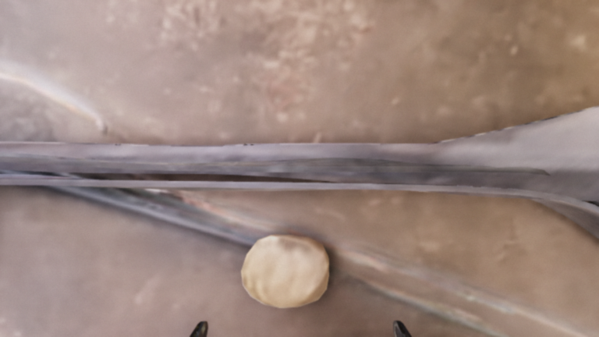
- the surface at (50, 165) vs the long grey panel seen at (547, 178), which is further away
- Probably the surface at (50, 165).
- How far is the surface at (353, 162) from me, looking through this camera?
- 121 mm, roughly.
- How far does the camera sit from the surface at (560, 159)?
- Its depth is about 110 mm.
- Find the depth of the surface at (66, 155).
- Estimated at 144 mm.
